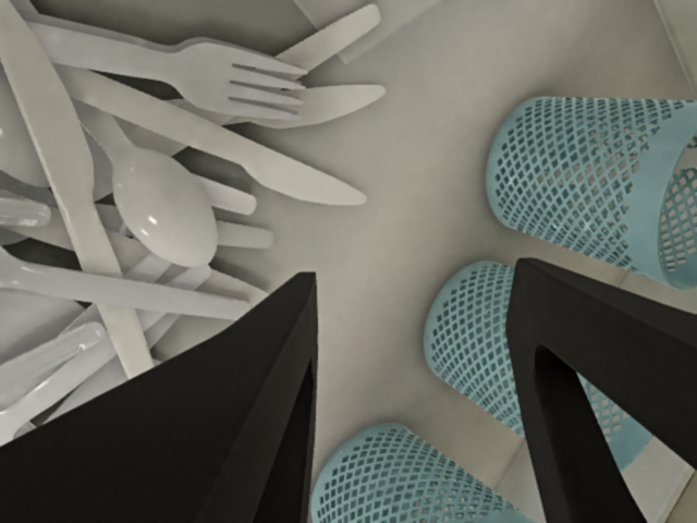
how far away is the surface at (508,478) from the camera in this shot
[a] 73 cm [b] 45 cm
b

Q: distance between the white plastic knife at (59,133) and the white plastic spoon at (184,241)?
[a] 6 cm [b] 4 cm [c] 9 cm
a

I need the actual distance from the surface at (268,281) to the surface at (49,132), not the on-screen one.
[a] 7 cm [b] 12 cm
b

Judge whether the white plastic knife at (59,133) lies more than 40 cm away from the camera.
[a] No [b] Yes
a

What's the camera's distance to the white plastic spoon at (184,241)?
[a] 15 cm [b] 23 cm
b

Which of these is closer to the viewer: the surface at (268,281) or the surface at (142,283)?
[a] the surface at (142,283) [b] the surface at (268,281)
a

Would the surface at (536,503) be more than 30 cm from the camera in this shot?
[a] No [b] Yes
b

